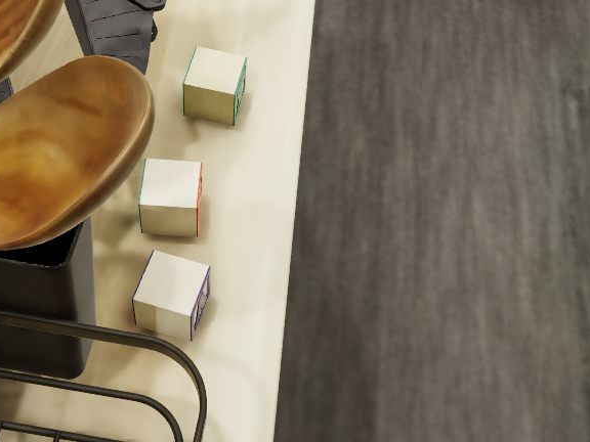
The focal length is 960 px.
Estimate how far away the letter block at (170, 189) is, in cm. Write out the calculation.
Actual size ≈ 4.0 cm
Edges: (167, 235), (172, 160)
Apparent size = sqrt((172 - 167)^2 + (235 - 160)^2) = 75 px
Distance from the camera = focal length * actual size / apparent size = 960 * 4.0 / 75 = 51.2 cm
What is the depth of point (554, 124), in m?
1.702
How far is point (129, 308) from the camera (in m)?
0.489
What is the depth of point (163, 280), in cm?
46.7
